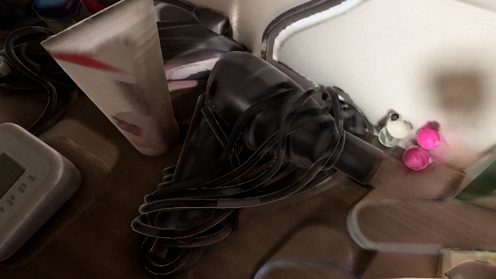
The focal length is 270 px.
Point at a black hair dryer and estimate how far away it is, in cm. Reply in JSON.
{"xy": [251, 100], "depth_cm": 23.4}
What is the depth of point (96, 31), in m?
0.166
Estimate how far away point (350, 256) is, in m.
0.249
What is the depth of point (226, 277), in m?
0.241
